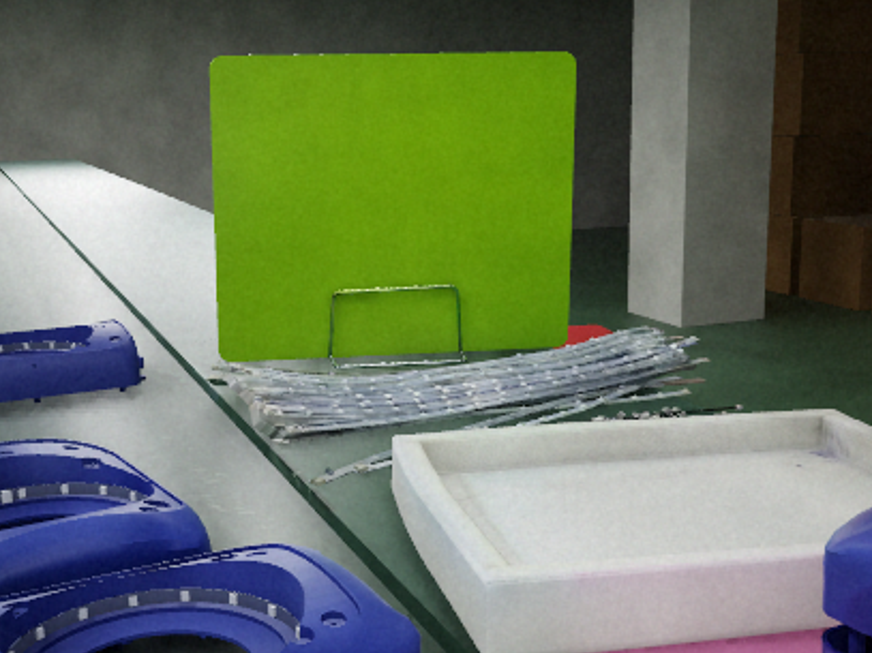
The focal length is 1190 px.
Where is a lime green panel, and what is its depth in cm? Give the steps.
Location: (373, 172)
Endpoints: (214, 212), (572, 208)
Size in the image = √((572 - 214)² + (212 - 208)²) = 358 px
True size ≈ 39.2 cm
Depth = focal length × true size / size in the image = 1190 × 39.2 / 358 = 130.3 cm
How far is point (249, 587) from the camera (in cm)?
64.5
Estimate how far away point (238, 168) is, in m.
1.26
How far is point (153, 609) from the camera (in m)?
0.65
